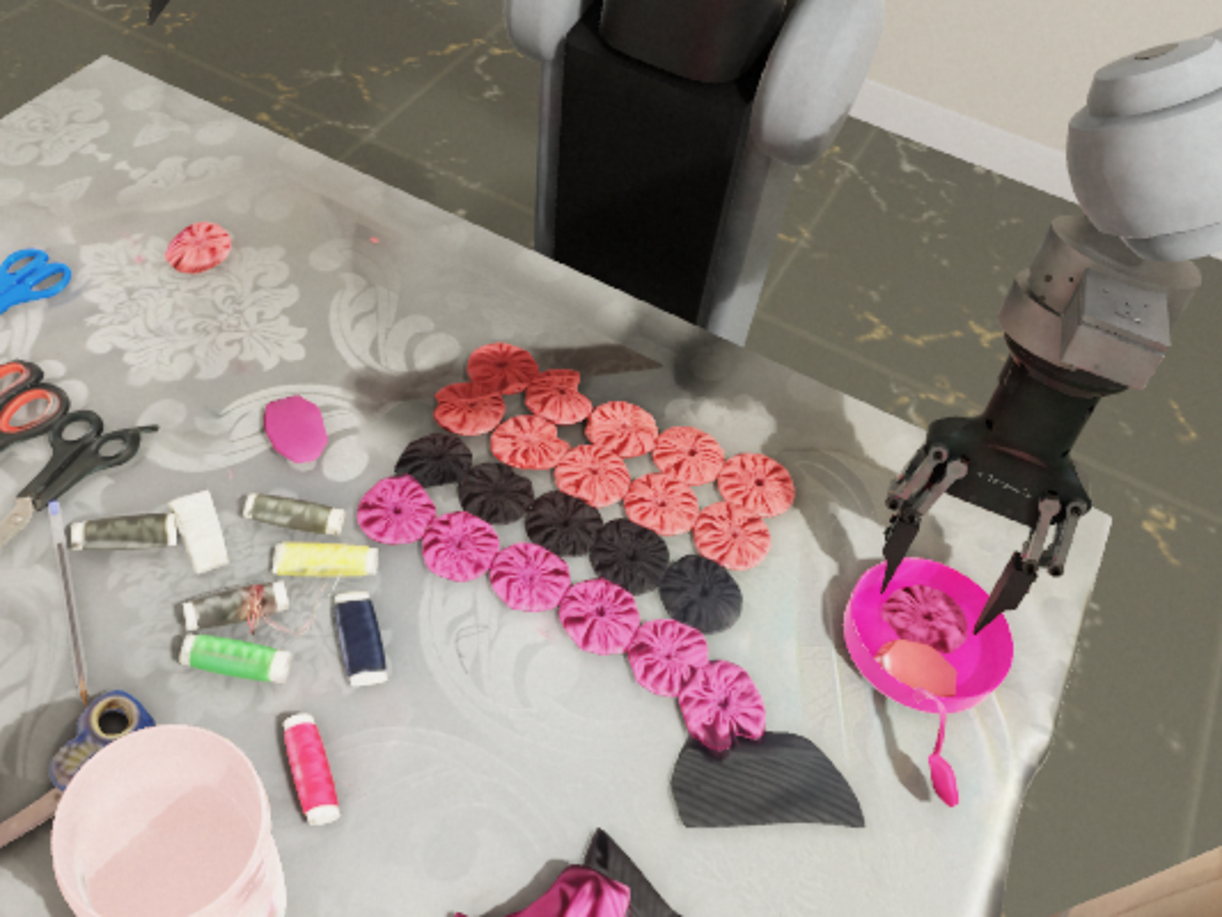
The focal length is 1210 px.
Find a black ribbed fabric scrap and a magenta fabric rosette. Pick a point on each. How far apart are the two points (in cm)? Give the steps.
Black ribbed fabric scrap: pixel (721, 789), depth: about 66.0 cm
Magenta fabric rosette: pixel (948, 620), depth: about 74.3 cm
Gap across the image: about 17.2 cm
Depth gap = 74.3 - 66.0 = 8.3 cm
Distance = sqrt(gap across the image^2 + depth gap^2) = sqrt(17.2^2 + 8.3^2) = 19.1 cm
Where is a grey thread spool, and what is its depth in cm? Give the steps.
Location: (225, 615)
Edge pixels: (185, 620), (288, 603)
Apparent size = sqrt((288 - 185)^2 + (620 - 603)^2) = 104 px
True size: about 5.8 cm
Distance = focal length * true size / apparent size = 1210 * 5.8 / 104 = 67.5 cm
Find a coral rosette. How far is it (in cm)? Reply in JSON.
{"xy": [189, 255], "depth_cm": 90.0}
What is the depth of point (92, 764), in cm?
52.8
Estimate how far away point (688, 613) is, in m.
0.732
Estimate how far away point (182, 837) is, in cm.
61.5
